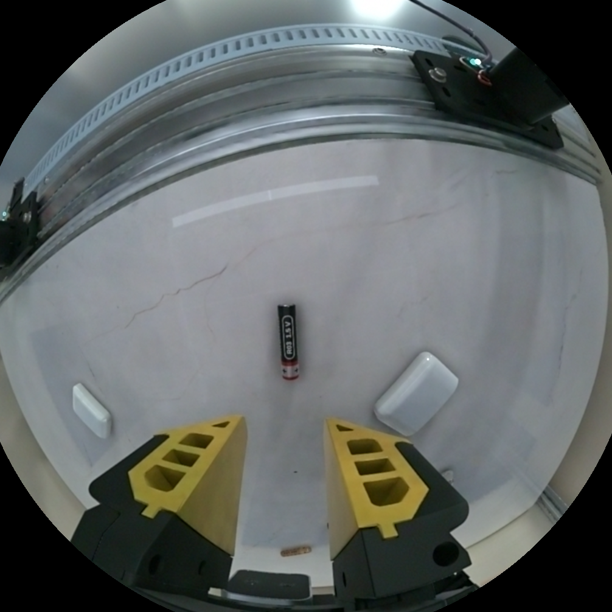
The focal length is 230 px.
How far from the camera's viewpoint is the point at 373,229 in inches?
4.86

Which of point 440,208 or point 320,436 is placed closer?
point 440,208

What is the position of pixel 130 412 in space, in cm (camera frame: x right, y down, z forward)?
(-15.4, 9.5, 14.6)

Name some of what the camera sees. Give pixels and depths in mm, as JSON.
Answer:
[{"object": "battery", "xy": [287, 313], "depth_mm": 121}]

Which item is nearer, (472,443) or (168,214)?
(168,214)

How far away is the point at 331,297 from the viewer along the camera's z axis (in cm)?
13.0

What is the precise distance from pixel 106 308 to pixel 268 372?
0.138m

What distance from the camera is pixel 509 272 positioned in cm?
12.6

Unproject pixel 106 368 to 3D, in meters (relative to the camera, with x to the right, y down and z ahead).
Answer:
(-0.171, 0.055, 0.140)

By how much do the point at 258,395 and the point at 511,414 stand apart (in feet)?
0.792

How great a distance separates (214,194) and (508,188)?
8.59 inches

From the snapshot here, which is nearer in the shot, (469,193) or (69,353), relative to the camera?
(469,193)

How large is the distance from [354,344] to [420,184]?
11.0cm

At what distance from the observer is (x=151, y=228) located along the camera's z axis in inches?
4.85

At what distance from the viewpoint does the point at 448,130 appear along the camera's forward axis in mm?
115

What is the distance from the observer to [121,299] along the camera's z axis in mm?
131

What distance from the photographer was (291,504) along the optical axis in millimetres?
159

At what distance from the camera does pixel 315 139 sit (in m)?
0.126
